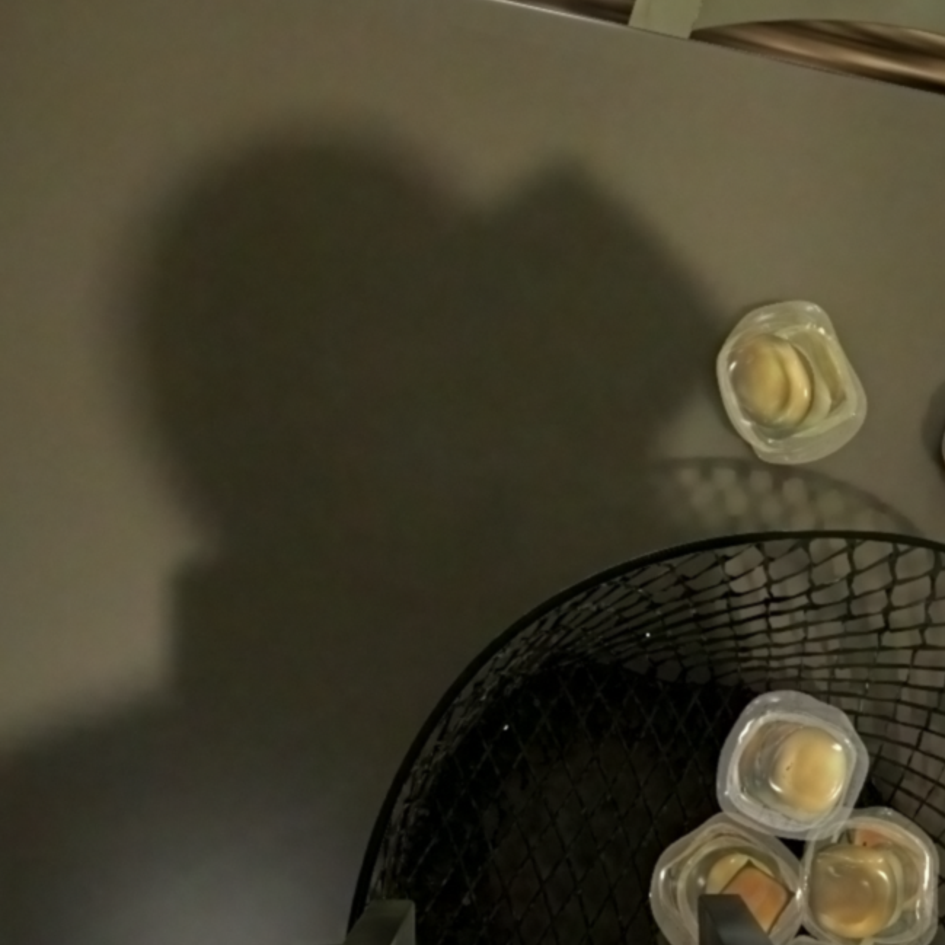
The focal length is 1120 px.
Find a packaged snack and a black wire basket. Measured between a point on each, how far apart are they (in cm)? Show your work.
Packaged snack: pixel (807, 374), depth ≈ 32.0 cm
Black wire basket: pixel (564, 669), depth ≈ 33.0 cm
Offset in the image plane ≈ 11.0 cm
Depth offset = 33.0 - 32.0 = 1.0 cm
Total distance = √(offset in the image plane² + depth offset²) = √(11.0² + 1.0²) = 11.0 cm
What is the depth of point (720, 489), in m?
0.35
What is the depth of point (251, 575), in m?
0.32
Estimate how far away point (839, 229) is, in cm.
37.5
